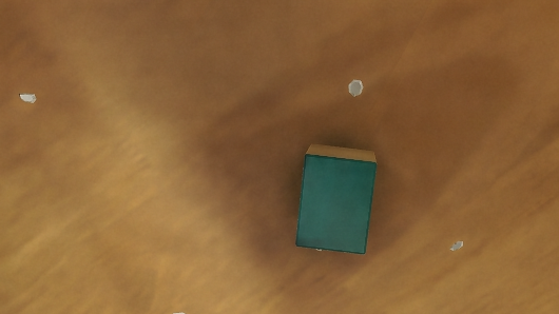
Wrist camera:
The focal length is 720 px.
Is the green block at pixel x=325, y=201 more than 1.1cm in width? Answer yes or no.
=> yes
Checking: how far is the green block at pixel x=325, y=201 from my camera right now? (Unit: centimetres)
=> 23.5cm
